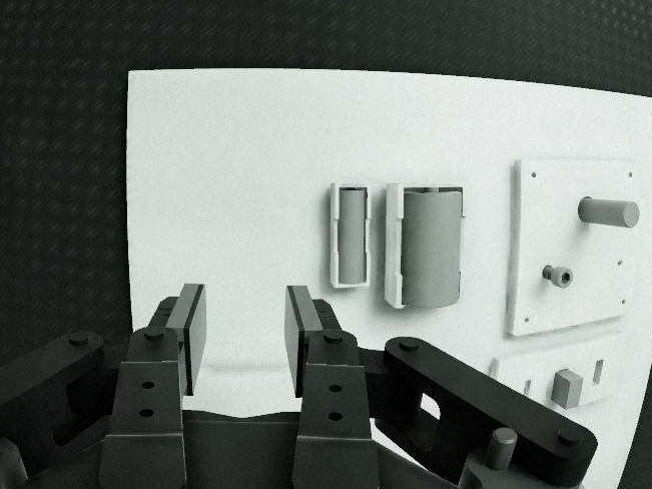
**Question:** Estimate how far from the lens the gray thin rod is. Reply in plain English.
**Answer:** Measured from the camera, the gray thin rod is 0.234 m away.

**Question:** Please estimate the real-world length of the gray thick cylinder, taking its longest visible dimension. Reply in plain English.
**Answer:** The maximum extent of the gray thick cylinder is roughly 0.062 m.

